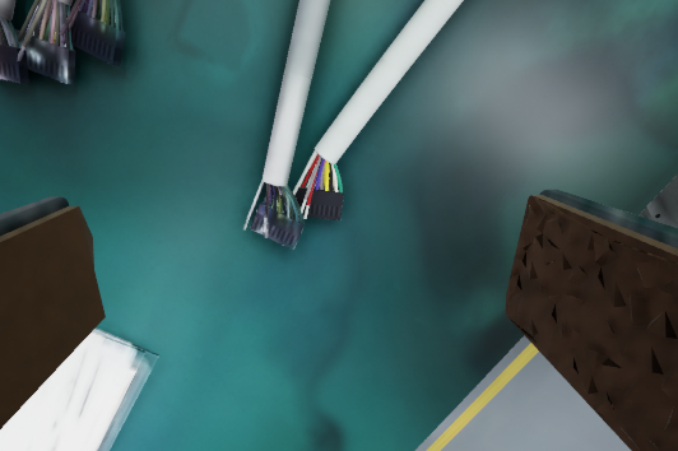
To point right at the white cable at (426, 29), I need to shift 5.0 centimeters right and 5.7 centimeters up.
To aim directly at the spot at (190, 77), the end effector must shift, in its own camera frame, up.
The side of the gripper that the spot at (190, 77) is on is the left.
Counting only the direction the gripper points, the white cable at (426, 29) is ahead of the jaw tips by 12.2 centimeters.
In the gripper's forward direction, the gap from the tips to the spot at (190, 77) measures 13.5 centimeters.
